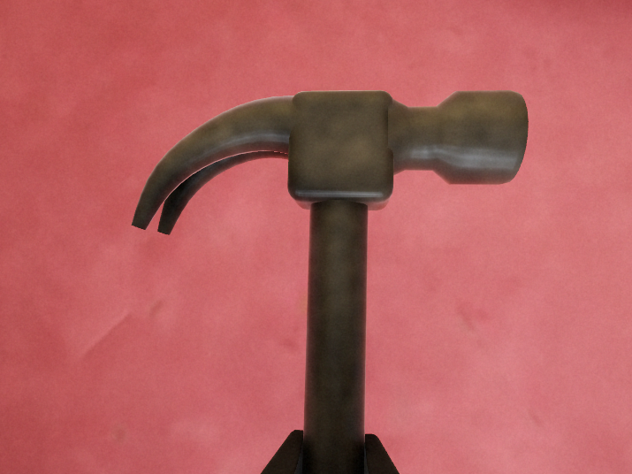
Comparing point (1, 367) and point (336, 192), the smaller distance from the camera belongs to point (336, 192).
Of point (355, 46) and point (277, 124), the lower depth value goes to point (277, 124).
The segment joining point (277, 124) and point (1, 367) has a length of 17.6 cm.
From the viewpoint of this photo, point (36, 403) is 18.0 cm away.
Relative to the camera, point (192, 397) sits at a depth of 17.5 cm.
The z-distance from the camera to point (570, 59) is 17.2 cm.
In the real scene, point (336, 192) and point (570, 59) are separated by 14.7 cm, point to point.
